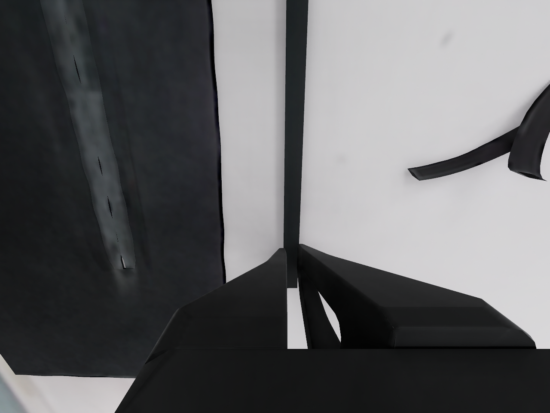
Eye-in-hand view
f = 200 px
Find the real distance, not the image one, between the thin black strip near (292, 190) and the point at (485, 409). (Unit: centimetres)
around 7.9 cm
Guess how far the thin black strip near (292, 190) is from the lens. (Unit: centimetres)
around 9.3 cm
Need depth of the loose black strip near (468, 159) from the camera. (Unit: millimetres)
around 89 mm
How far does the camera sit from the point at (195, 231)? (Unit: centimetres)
around 10.3 cm
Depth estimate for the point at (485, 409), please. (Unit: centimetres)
around 2.1 cm
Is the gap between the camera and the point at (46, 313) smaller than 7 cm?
no
